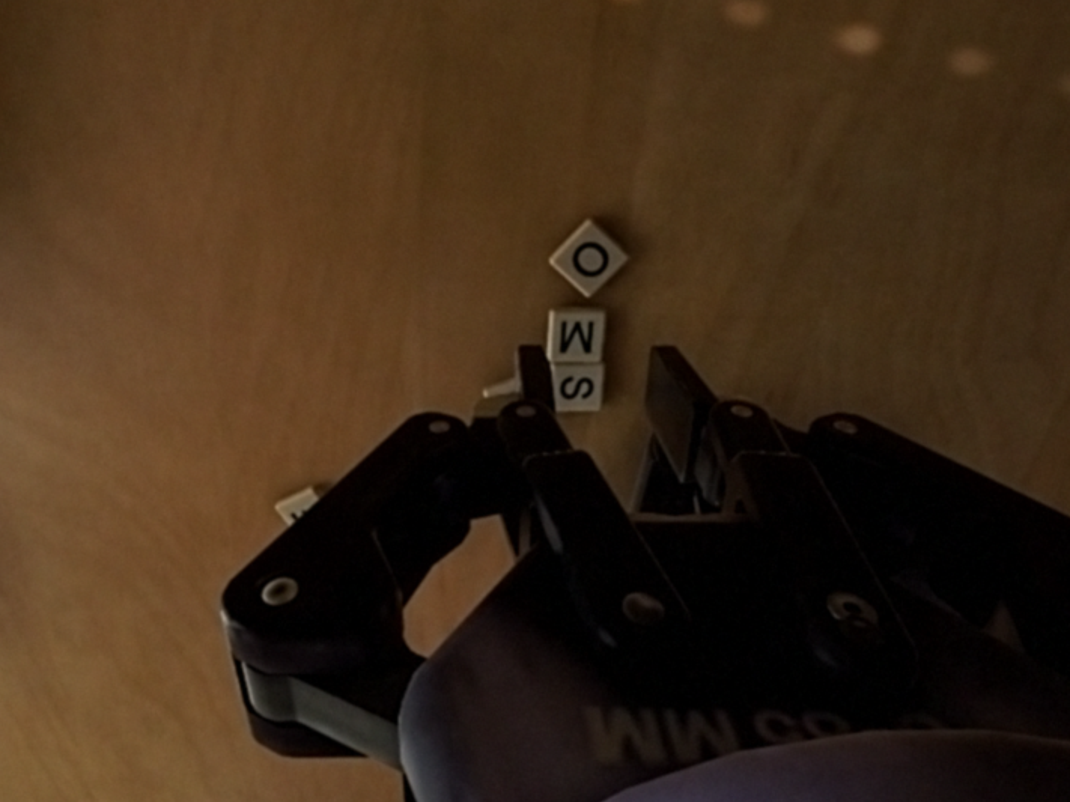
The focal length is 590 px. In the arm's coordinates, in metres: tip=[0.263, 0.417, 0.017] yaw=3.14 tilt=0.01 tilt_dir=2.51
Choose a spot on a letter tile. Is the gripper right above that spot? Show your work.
Letter tile: at (592, 252)
Where the gripper would land: (576, 336)
Gap right in the picture ≈ 0.003 m
Gap up in the picture ≈ 0.029 m
Picture right, in the arm's axes = (cos(yaw), sin(yaw)) = (cos(3.14), sin(3.14)) = (-1.000, 0.002)
Picture up, in the arm's axes = (-sin(yaw), cos(yaw)) = (-0.002, -1.000)
Move = gap right × picture right + gap up × picture up = 0.003 × (-1.000, 0.002) + 0.029 × (-0.002, -1.000) = (-0.003, -0.029) m
Target = tip + move = (0.263, 0.417) + (-0.003, -0.029) = (0.260, 0.388) m
Length of the move = √((-0.003)² + (-0.029)²) = 0.029 m
Lined up (within 0.02 m)? 0.029 ≥ 0.02, so no
